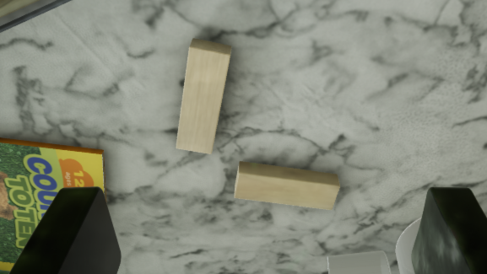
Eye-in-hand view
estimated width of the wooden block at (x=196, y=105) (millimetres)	25
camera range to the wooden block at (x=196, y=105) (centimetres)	28
